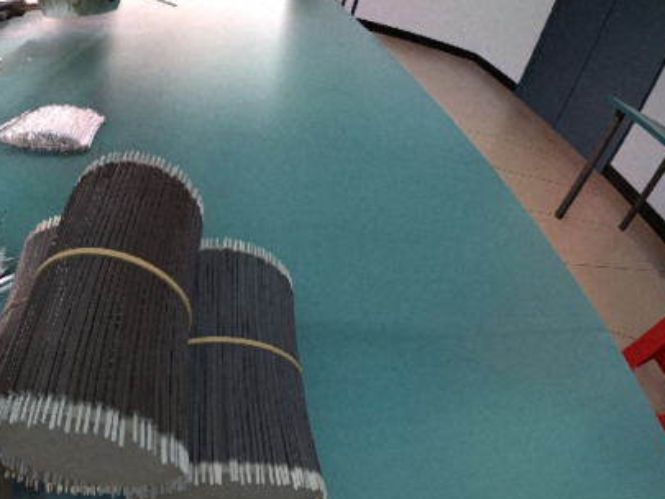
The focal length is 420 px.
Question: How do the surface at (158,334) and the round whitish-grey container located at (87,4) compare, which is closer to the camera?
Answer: the surface at (158,334)

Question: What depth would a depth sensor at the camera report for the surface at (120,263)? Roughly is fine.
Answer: Somewhere near 0.09 m.

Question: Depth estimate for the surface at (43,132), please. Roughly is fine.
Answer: The surface at (43,132) sits about 0.24 m away.

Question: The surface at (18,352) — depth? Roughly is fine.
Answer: About 0.07 m from the camera.

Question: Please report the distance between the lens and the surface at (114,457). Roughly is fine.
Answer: It's 0.07 m away.

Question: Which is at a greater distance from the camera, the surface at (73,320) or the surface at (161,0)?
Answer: Looks like the surface at (161,0).

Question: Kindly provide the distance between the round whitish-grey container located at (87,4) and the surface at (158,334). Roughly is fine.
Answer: It comes to 0.47 m.

